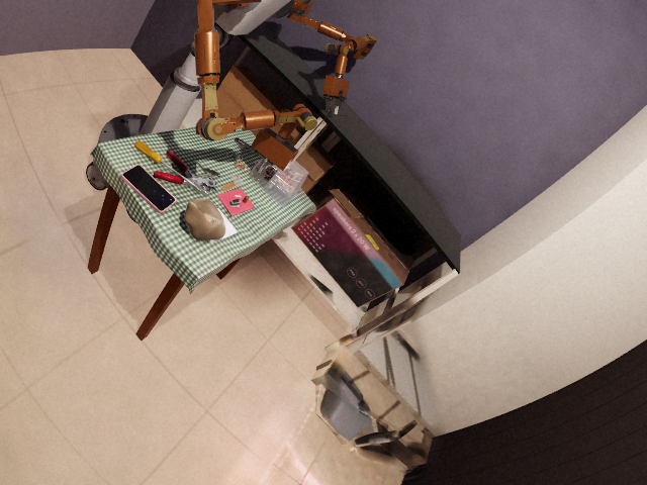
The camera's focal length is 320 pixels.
[request] camera to the red handled hole punch pliers located at <175, 179> distance pls
[reply] 0.91 meters, roughly.
[request] what depth is the printed cardboard box located at <334, 225> at
[reply] Estimated at 1.80 meters.
[request] distance from camera to pixel <287, 118>?
[reply] It's 0.99 meters away.
[request] Estimate depth: the phone located at <150, 190>.
[reply] Approximately 0.83 meters.
[request] the camera and the dark grey container located at <349, 421> more than 1 meter apart? (Y/N)
[reply] Y
[request] between pixel <180, 19> and the brown stone located at <213, 225> which is further from camera
[reply] It's pixel <180, 19>.
[request] Given 1 meter, is pixel <283, 109> nearer the camera than that? (Y/N)
[reply] N
[request] For this image, determine the depth of pixel <328, 256>.
[reply] It's roughly 1.88 meters from the lens.
